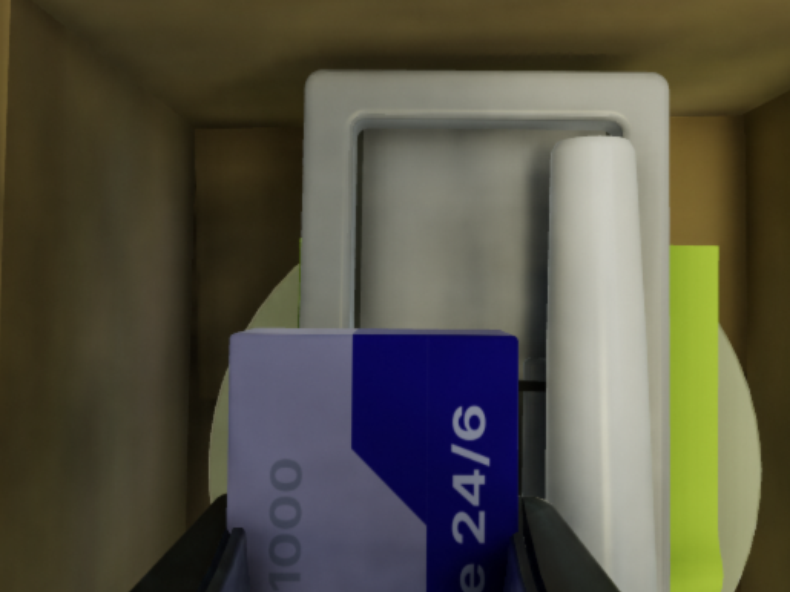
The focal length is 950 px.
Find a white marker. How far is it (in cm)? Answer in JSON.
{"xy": [605, 483], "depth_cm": 13.0}
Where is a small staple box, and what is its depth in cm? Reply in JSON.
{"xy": [359, 508], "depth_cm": 8.7}
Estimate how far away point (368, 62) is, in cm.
16.3
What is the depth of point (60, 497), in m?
0.137
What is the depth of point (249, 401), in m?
0.088
